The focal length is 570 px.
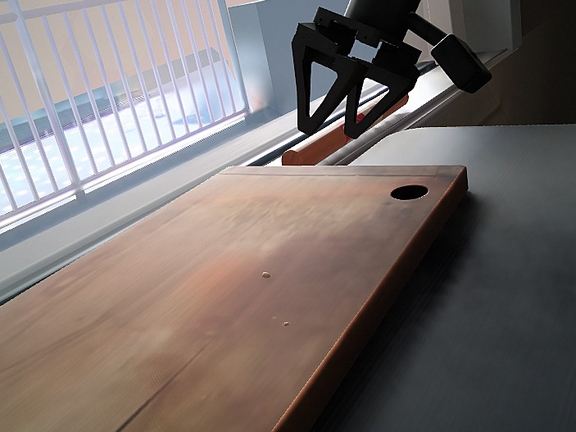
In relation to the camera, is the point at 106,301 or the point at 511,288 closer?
the point at 511,288

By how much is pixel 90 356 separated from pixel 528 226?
311 mm

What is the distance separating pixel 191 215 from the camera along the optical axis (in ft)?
1.672

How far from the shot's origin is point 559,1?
58.23 inches

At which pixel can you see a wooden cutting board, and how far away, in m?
[209, 285], 0.379 m

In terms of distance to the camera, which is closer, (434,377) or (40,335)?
(434,377)

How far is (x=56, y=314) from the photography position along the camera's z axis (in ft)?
1.261

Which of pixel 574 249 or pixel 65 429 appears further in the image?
pixel 574 249

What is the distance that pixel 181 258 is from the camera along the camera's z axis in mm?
428

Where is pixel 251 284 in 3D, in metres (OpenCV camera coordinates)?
(-0.023, 0.044, 0.369)

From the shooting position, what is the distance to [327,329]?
0.307m

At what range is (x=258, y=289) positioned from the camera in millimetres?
361

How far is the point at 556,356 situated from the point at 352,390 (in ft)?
0.340

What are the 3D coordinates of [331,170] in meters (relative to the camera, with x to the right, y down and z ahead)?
(0.042, -0.044, 0.549)

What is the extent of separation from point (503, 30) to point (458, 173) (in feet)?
2.636

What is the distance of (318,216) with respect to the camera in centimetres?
45.0

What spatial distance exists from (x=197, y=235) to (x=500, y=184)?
266 millimetres

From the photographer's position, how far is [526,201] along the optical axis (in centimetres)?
45.6
